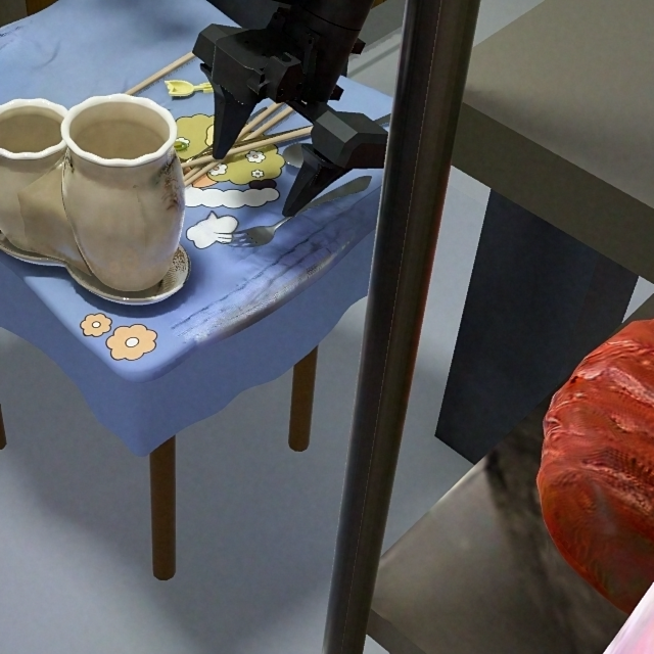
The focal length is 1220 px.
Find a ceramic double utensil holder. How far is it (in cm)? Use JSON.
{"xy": [131, 219], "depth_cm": 93.6}
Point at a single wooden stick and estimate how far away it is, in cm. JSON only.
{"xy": [192, 56], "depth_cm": 126.5}
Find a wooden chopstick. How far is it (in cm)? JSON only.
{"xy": [301, 131], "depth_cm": 118.6}
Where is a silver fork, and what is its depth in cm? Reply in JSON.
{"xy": [268, 233], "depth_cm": 109.3}
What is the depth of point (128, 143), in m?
0.991
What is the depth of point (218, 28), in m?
0.983
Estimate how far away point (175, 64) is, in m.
1.250
